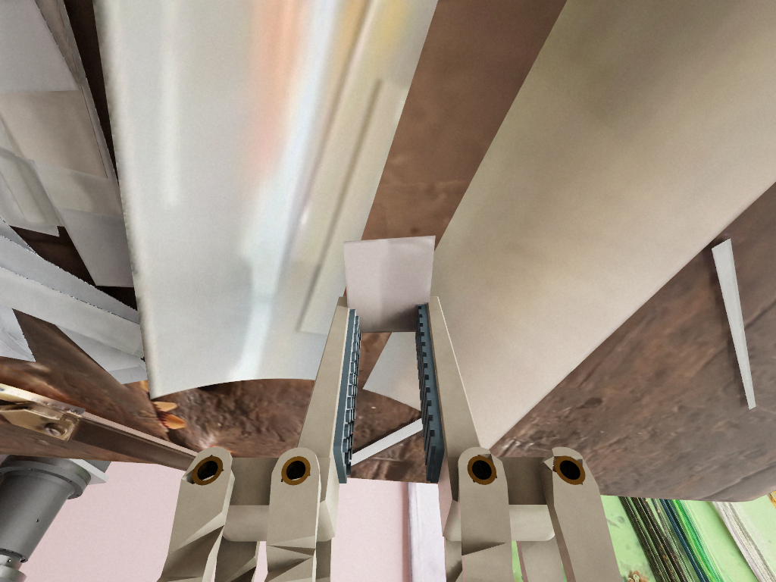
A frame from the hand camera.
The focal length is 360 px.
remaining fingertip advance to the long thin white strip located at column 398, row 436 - 29 millimetres
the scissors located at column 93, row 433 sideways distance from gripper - 180 millimetres left
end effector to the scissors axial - 22 millimetres
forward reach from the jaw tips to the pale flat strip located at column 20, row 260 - 27 millimetres
